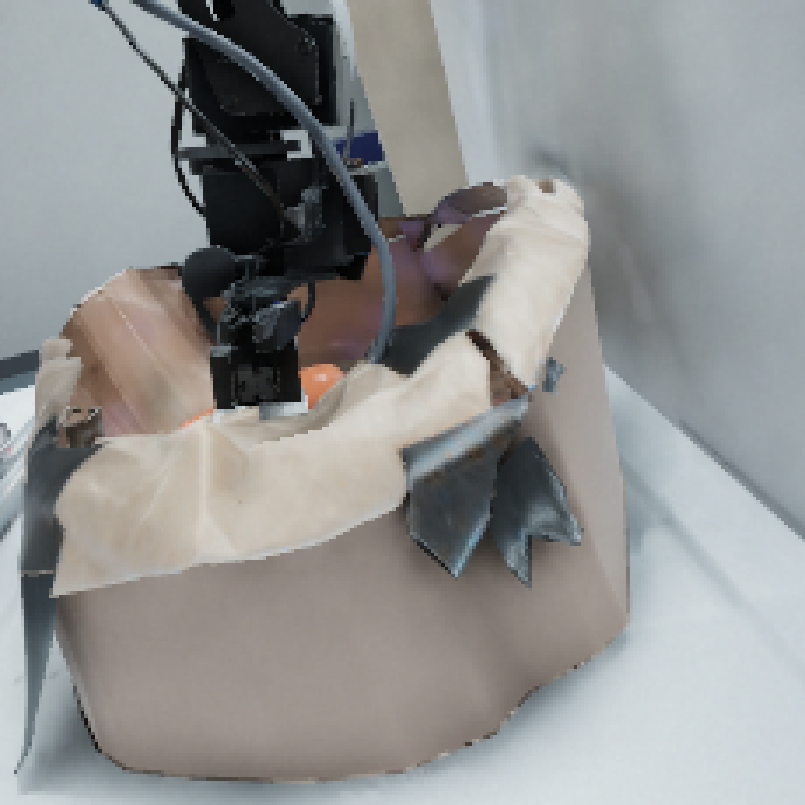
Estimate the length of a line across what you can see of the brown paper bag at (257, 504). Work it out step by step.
Real span ≈ 16.5 cm
Endpoints: (21, 539), (615, 451)
Span in pixels = √((615 − 21)² + (539 − 451)²) = 600 px
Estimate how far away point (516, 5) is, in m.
0.297
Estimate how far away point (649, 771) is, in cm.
14.5
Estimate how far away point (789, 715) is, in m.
0.148
